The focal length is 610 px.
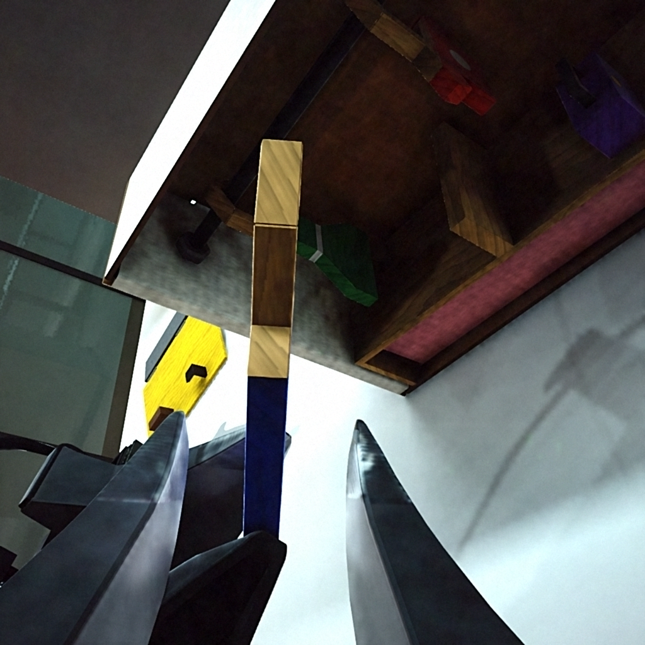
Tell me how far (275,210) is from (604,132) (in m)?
0.147

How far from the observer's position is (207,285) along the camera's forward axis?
10.57 inches

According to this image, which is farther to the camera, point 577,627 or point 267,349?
point 577,627

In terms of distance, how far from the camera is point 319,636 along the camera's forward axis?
0.312 m

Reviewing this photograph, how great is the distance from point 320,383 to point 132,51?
1.435ft

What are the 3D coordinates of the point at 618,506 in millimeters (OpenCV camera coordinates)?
(100, 62, 207)

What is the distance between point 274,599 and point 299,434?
0.322 ft

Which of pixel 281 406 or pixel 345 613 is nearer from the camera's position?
pixel 281 406

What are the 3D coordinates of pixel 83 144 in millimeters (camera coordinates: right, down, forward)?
(-276, -206, 707)

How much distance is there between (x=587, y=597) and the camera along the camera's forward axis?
0.205 m

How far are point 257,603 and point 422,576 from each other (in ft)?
0.181

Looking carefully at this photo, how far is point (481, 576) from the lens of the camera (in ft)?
0.798

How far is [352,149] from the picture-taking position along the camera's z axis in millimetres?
275

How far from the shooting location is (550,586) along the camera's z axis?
0.218 metres

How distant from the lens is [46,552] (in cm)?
7.6

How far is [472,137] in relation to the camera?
10.75 inches

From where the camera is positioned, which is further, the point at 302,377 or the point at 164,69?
the point at 164,69

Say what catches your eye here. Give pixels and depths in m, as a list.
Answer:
- rail [330,57]: 0.207 m
- shelf [455,251]: 0.261 m
- green toy [342,251]: 0.277 m
- blue toy [265,286]: 0.102 m
- purple block [606,129]: 0.197 m
- red toy [439,67]: 0.196 m
